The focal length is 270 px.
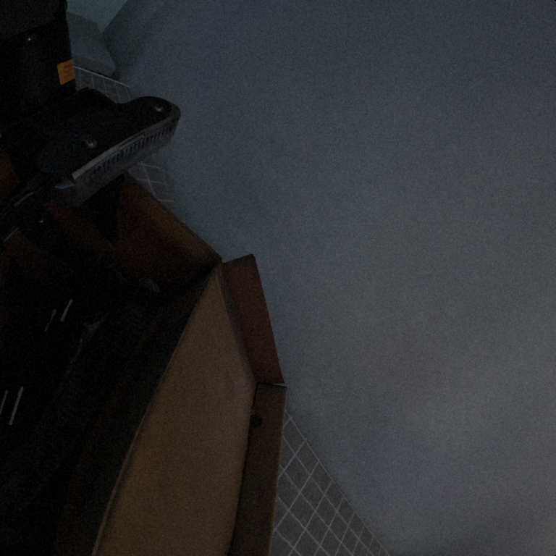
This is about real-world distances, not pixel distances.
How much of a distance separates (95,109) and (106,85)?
641mm

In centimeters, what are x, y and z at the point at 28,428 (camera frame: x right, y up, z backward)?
(-12.8, -7.7, -8.0)

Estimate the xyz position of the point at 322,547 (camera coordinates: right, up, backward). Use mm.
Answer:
(66, -402, -255)

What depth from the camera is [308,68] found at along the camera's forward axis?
13.91 inches

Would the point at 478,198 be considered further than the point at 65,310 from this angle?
Yes

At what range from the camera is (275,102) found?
15.26 inches

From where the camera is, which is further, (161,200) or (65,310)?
(161,200)

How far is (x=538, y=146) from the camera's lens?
0.211 m

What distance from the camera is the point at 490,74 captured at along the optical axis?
0.734 ft

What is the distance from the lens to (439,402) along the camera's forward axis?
12.22 inches

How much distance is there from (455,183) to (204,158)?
1.393 feet

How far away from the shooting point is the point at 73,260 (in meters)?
0.168

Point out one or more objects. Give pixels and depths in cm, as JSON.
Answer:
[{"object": "black shoe", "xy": [54, 330], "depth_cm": 12.7}]

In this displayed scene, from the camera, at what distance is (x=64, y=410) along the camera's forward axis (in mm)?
102

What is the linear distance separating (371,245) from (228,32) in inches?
21.94

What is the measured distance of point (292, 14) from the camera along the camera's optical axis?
34.8cm

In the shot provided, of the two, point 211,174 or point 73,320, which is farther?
point 211,174

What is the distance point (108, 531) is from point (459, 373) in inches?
15.76
